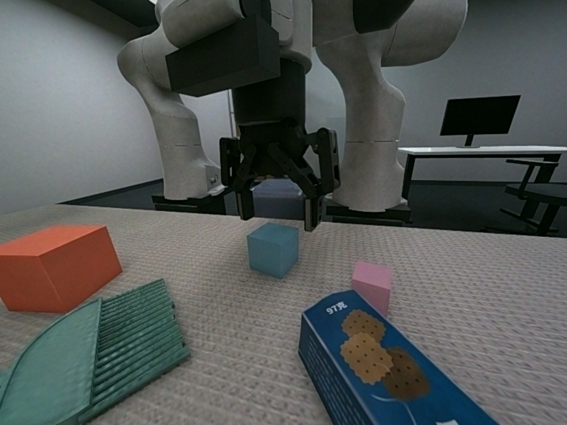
> How far from the camera would you say pixel [187, 320] is? Report lengths in millimetres. Reply in plain English.
It's 195 mm away.
> How far from the camera would you say the green hand brush near [57, 384] is? Report lengths in millimetres. Reply in plain English.
It's 139 mm away.
> How far from the camera would you say the orange cube near [68, 275] is? Report lengths in millimetres. Reply in plain English.
It's 207 mm away.
> How far from the camera would you say the blue cube near [275, 259] is? Report lengths in millimetres. Reply in plain English.
It's 242 mm away.
> How far from the camera would you say pixel [258, 40] is? Report lengths in millimetres. Reply in plain English.
It's 116 mm away.
> How far from the camera would you say pixel [264, 335] is? Report lengths in millimetres. Reply in plain English.
It's 178 mm away.
> Is the gap between the camera and pixel [200, 52] smaller than 200 mm?
yes
